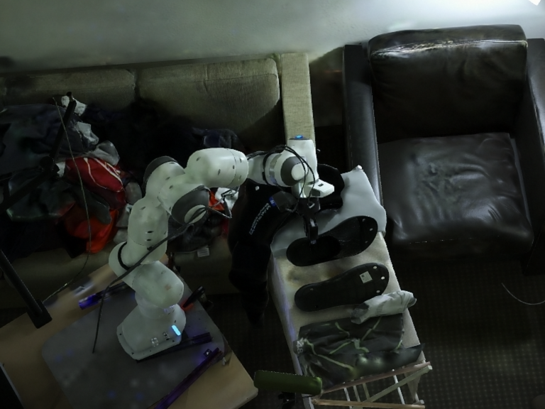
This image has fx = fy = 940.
Weighing the dark grey clothing seen at (348, 348) against point (157, 117) for camera distance, the nearer is the dark grey clothing seen at (348, 348).
Along the camera's viewing axis, the rack seen at (353, 383) is 9.1 ft out.
Of point (434, 138) and the black slipper seen at (356, 235), the one sitting further away is point (434, 138).
Seen from the camera, point (466, 349) lies at a depth of 12.7 ft.
A string stretched from the red clothing seen at (98, 170) to the black slipper seen at (356, 235) would measure 3.9 ft.
